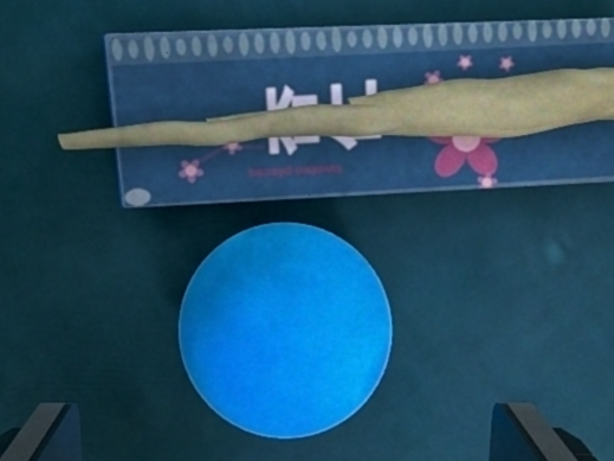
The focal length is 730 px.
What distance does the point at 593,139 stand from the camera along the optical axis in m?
0.223

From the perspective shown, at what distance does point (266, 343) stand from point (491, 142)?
0.091 m

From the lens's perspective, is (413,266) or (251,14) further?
(413,266)

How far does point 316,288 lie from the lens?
0.627 ft

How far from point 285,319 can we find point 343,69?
0.074m

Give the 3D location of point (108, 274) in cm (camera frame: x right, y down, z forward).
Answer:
(-6.6, 1.5, 23.9)

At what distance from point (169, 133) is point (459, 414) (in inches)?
5.86

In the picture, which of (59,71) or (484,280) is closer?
(59,71)

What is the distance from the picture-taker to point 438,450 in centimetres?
27.0

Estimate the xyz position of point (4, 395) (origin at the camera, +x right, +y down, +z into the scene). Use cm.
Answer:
(-10.3, 5.6, 24.4)

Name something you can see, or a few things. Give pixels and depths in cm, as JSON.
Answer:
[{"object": "blue ball", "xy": [322, 312], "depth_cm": 18.9}, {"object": "long beige stick", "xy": [495, 116], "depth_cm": 20.3}]

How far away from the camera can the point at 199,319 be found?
19.6cm

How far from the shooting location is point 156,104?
0.204 meters

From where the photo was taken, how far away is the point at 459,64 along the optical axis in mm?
213

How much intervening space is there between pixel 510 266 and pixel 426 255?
0.030m

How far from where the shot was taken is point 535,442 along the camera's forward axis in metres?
0.132

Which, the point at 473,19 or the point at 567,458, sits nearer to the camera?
the point at 567,458

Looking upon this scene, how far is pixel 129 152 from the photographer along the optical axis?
0.206 metres
